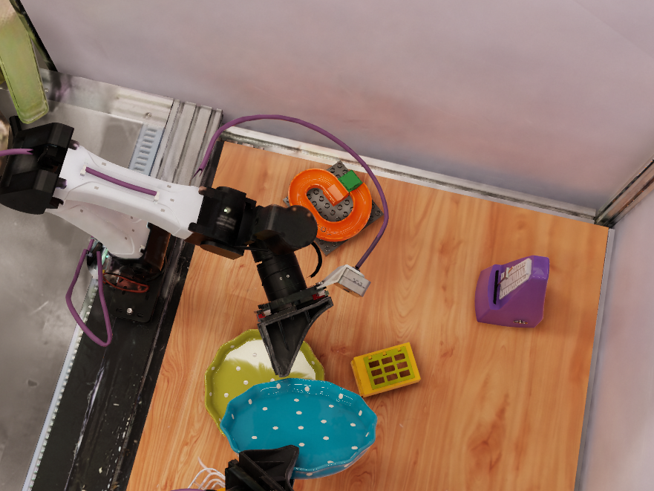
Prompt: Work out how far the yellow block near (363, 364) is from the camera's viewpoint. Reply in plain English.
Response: The yellow block near (363, 364) appears at a camera distance of 4.5 ft.

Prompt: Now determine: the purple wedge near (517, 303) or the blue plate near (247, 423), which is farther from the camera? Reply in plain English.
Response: Ranking the purple wedge near (517, 303) and the blue plate near (247, 423) by depth, the farther comes out as the purple wedge.

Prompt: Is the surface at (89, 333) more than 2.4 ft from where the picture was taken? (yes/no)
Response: yes

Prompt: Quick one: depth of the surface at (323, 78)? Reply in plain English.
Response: Along the camera's viewing axis, the surface at (323, 78) is 4.5 ft out.

